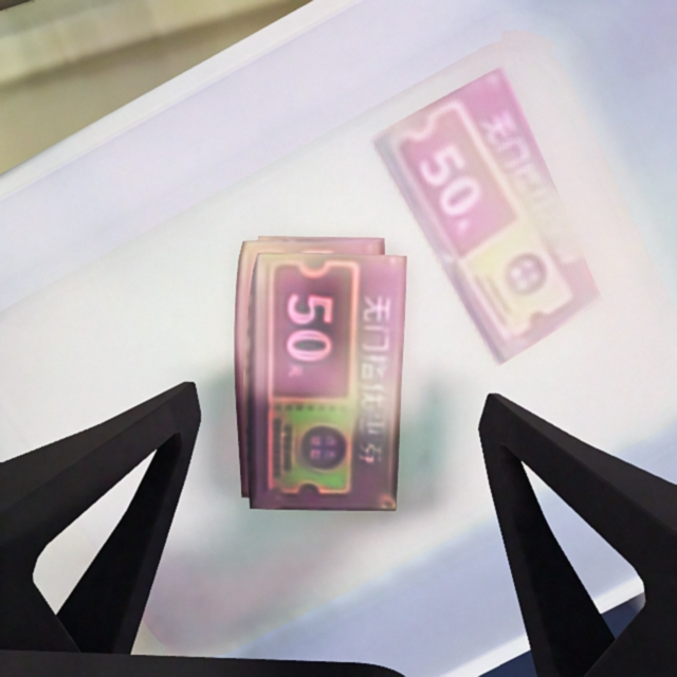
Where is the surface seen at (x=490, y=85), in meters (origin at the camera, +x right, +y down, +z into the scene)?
(0.072, -0.120, 0.189)

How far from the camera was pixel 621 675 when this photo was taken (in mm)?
62

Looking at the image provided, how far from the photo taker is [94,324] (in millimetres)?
197

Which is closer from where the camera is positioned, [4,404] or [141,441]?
[141,441]

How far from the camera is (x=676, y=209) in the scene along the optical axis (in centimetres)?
18.2

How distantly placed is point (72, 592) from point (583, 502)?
0.10 metres

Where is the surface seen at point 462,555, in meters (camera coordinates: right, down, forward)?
(0.064, 0.111, 0.204)

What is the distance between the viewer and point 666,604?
5.4 cm

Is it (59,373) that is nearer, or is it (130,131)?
(130,131)

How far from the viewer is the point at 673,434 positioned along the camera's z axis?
0.678 feet

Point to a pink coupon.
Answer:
(453,189)

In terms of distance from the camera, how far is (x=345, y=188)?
0.19 metres

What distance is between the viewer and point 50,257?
180 mm

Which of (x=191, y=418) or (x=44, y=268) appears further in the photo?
(x=44, y=268)

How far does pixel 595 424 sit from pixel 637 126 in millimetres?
144

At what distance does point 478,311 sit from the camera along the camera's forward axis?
0.656 feet

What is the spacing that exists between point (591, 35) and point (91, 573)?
262 millimetres

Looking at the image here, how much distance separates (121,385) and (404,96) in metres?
0.20
